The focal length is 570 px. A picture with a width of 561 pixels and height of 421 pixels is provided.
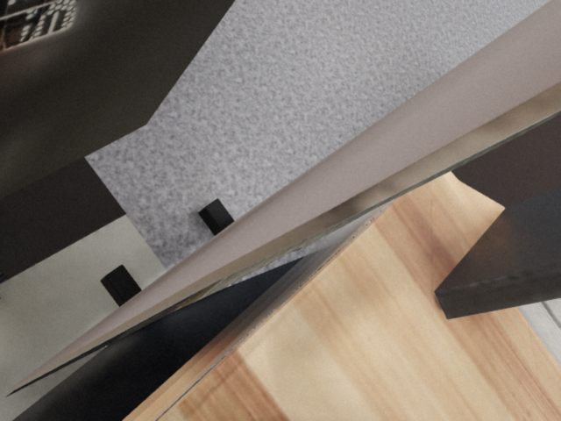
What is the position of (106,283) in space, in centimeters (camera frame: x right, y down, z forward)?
(-23.8, 10.0, 77.5)

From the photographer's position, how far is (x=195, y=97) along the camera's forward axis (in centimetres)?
97.5

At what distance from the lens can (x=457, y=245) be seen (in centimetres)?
28.6

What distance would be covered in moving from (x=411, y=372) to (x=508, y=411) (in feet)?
0.199

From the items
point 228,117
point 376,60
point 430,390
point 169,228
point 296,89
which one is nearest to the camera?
point 430,390

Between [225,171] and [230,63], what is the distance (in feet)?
0.723

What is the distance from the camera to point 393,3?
136.5 centimetres

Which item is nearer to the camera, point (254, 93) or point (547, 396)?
point (547, 396)

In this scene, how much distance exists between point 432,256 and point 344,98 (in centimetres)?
93.0

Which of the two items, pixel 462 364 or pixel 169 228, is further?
pixel 169 228

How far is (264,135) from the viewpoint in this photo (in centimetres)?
102.6

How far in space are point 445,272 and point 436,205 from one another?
0.114 feet

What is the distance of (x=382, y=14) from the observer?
1.329 m

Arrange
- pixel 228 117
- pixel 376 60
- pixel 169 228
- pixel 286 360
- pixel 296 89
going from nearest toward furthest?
pixel 286 360 < pixel 169 228 < pixel 228 117 < pixel 296 89 < pixel 376 60

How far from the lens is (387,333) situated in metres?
0.244

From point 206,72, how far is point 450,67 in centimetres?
68.7

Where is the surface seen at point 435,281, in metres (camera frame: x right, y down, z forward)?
(0.073, 0.034, 0.269)

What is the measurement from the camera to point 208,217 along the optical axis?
2.911 feet

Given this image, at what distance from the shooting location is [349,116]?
3.796 feet

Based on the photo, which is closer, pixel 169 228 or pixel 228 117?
pixel 169 228

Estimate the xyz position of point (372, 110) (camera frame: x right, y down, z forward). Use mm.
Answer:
(194, -210, 1198)

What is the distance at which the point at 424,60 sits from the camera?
1.356m

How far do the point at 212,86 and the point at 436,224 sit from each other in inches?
30.67
